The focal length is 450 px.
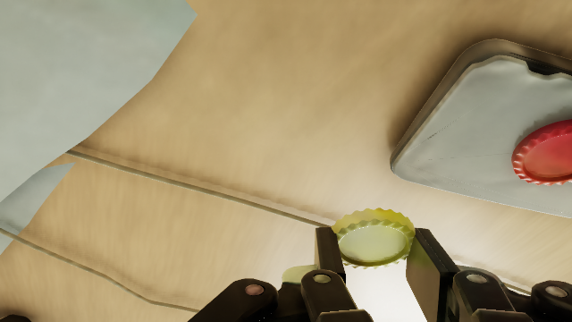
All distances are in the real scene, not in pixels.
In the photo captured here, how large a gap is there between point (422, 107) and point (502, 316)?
0.083 m

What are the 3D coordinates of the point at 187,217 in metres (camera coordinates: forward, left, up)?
(0.213, 0.047, -0.027)

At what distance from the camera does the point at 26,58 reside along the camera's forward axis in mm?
137

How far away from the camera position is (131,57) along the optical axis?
141 mm

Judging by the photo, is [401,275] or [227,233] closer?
[227,233]

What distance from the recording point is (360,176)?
0.190 metres

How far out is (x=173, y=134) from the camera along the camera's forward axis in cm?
17.3

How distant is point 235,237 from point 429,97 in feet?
0.389

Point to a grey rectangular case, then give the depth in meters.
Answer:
(500, 79), 0.140 meters

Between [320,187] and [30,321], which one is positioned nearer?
[320,187]

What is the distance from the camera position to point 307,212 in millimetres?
209

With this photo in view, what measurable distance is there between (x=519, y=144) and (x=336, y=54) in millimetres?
74

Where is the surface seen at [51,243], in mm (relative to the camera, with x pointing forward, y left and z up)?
(231, 122, -43)

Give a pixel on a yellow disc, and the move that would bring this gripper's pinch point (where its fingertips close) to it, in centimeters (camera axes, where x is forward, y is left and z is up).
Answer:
(381,236), offset (-0.9, -0.2, 0.7)

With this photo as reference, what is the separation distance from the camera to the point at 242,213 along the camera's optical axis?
8.27 inches

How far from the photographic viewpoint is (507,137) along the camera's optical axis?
0.158 meters

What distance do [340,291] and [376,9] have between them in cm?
8.3

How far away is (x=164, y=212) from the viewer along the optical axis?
210 millimetres

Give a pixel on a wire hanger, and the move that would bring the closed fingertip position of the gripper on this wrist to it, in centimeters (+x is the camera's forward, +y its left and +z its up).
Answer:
(155, 176), offset (1.7, 8.7, 2.8)
